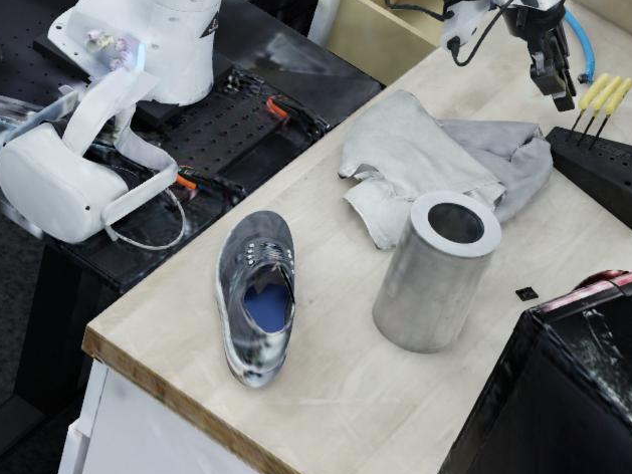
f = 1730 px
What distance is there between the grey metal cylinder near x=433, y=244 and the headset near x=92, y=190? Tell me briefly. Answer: Estimated: 0.44 m.
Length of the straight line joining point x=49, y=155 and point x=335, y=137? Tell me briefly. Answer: Around 0.35 m, point to point.
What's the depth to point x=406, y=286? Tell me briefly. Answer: It's about 1.85 m away.
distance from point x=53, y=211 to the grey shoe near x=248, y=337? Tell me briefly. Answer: It's about 0.36 m.
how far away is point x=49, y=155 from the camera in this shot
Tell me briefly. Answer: Estimated at 2.02 m.
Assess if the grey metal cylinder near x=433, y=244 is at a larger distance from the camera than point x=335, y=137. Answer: No.
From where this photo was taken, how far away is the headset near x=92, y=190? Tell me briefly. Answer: Maybe 2.01 m.
